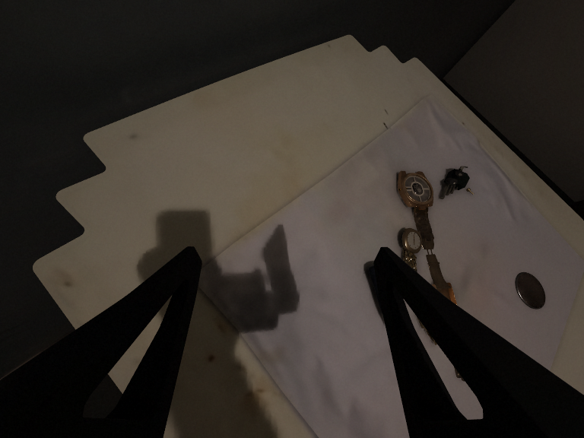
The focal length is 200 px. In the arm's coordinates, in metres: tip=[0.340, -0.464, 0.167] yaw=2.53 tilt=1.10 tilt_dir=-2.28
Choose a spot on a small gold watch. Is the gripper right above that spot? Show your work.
Small gold watch: pixel (409, 258)
Where the gripper would land: (265, 272)
Error right in the picture ≈ 0.190 m
Error up in the picture ≈ 0.020 m
Picture right, in the arm's axes = (cos(yaw), sin(yaw)) = (cos(2.53), sin(2.53)) = (-0.819, 0.574)
Picture up, in the arm's axes = (-sin(yaw), cos(yaw)) = (-0.574, -0.819)
Move = error right × picture right + error up × picture up = 0.190 × (-0.819, 0.574) + 0.020 × (-0.574, -0.819) = (-0.167, 0.093) m
New position = tip + move = (0.340, -0.464) + (-0.167, 0.093) = (0.173, -0.371) m
Length of the move = √((-0.167)² + 0.093²) = 0.191 m
Lined up (within 0.02 m)? 0.191 ≥ 0.02, so no
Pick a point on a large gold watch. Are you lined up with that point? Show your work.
Large gold watch: pixel (408, 188)
Where the gripper would land: (265, 272)
Error right in the picture ≈ 0.210 m
Error up in the picture ≈ 0.125 m
Picture right, in the arm's axes = (cos(yaw), sin(yaw)) = (cos(2.53), sin(2.53)) = (-0.819, 0.574)
Picture up, in the arm's axes = (-sin(yaw), cos(yaw)) = (-0.574, -0.819)
Move = error right × picture right + error up × picture up = 0.210 × (-0.819, 0.574) + 0.125 × (-0.574, -0.819) = (-0.244, 0.018) m
New position = tip + move = (0.340, -0.464) + (-0.244, 0.018) = (0.096, -0.446) m
Length of the move = √((-0.244)² + 0.018²) = 0.245 m
Lined up (within 0.02 m)? 0.245 ≥ 0.02, so no
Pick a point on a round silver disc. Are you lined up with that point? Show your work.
Round silver disc: pixel (522, 284)
Where the gripper would land: (265, 272)
Error right in the picture ≈ 0.382 m
Error up in the picture ≈ -0.013 m
Picture right, in the arm's axes = (cos(yaw), sin(yaw)) = (cos(2.53), sin(2.53)) = (-0.819, 0.574)
Picture up, in the arm's axes = (-sin(yaw), cos(yaw)) = (-0.574, -0.819)
Move = error right × picture right + error up × picture up = 0.382 × (-0.819, 0.574) + (-0.013) × (-0.574, -0.819) = (-0.305, 0.230) m
New position = tip + move = (0.340, -0.464) + (-0.305, 0.230) = (0.035, -0.234) m
Length of the move = √((-0.305)² + 0.230²) = 0.382 m
Lined up (within 0.02 m)? 0.382 ≥ 0.02, so no
